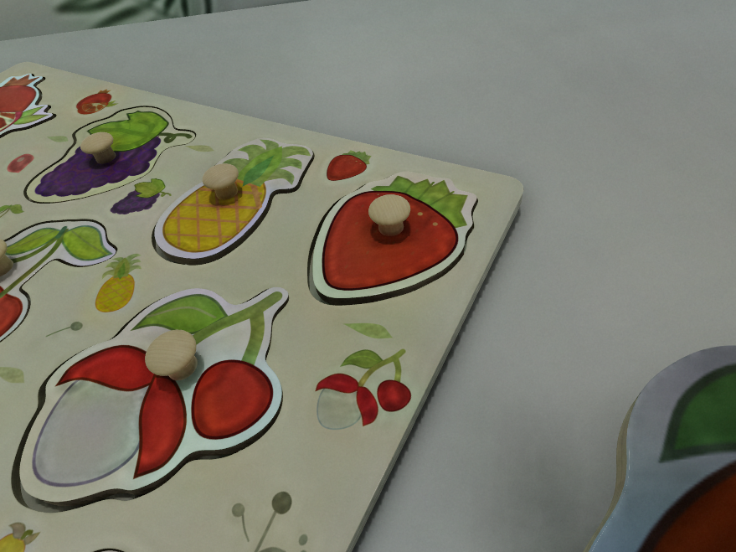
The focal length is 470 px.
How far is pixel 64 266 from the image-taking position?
157mm

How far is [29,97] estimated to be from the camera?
0.778 ft

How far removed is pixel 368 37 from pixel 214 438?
0.236 m

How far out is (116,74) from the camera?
0.266m

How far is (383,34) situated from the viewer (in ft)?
0.873

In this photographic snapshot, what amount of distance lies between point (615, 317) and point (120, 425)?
0.441 feet

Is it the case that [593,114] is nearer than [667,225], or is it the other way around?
[667,225]

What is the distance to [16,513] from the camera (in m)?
0.107

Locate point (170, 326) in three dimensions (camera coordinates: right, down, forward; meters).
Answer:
(-0.057, 0.015, 0.136)

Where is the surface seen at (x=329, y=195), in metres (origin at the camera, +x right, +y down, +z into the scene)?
(-0.014, -0.029, 0.166)

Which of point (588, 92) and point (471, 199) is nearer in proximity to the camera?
point (471, 199)

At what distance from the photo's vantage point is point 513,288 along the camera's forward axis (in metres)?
0.143

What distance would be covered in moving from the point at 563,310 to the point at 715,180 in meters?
0.082

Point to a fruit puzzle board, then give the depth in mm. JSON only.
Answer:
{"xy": [331, 375], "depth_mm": 121}

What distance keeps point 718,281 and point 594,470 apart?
0.072m

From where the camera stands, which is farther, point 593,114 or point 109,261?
point 593,114

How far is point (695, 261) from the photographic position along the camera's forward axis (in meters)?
0.144

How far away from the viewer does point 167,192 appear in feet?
0.581
